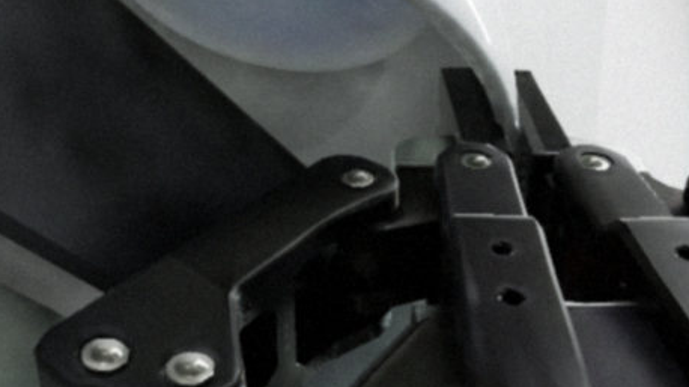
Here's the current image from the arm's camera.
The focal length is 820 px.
Operator: As seen in the photo, which lies farther from the camera: the spot at pixel (88,98) or the spot at pixel (540,339)?
Robot: spot at pixel (88,98)
Operator: As seen in the photo, which lies farther from the camera: the spot at pixel (301,190) or the spot at pixel (390,360)?
Robot: spot at pixel (301,190)
Operator: How far into the scene is the spot at pixel (107,101), counting from the camera in mm? Leave out the unit.
Robot: 118
Operator: Say the depth of the spot at pixel (74,133). Report lengths in mm. Leave out the unit.
Robot: 112
